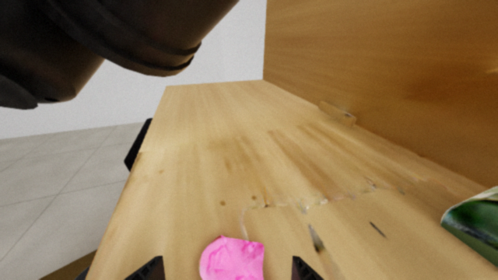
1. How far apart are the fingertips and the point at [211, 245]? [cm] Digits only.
3.3
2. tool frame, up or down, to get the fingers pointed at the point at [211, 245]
down
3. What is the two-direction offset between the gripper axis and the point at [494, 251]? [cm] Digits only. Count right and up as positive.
+23.2, -1.5
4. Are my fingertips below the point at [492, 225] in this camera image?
yes
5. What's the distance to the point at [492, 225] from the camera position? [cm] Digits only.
13.3
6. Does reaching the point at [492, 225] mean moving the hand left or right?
right
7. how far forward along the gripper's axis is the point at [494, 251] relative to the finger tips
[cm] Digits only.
1.6
